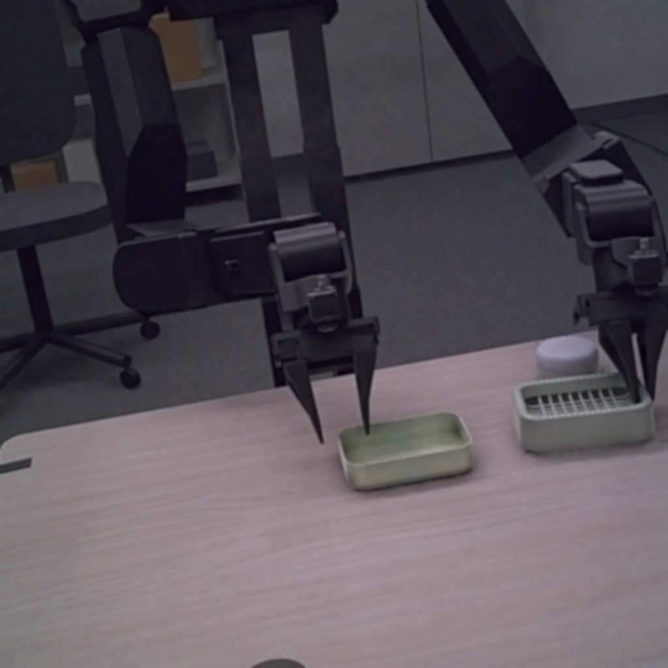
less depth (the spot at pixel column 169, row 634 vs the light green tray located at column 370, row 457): The spot at pixel column 169, row 634
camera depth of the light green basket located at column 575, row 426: 102.1 cm
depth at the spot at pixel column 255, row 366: 300.5 cm
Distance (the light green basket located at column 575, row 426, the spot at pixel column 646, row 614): 25.2 cm
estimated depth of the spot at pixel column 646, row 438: 102.6 cm
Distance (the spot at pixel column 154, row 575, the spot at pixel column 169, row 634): 8.8 cm
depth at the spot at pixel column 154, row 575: 93.1 cm
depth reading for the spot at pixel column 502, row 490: 98.6 cm
